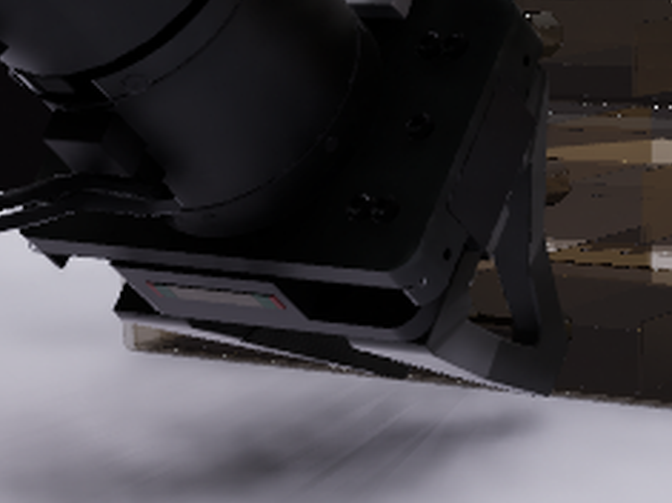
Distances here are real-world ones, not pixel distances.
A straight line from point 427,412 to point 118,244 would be 101 mm long.
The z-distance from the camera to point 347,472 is 593 mm.
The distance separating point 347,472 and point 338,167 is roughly 72 mm.
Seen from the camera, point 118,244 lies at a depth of 579 mm.
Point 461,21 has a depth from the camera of 564 mm.
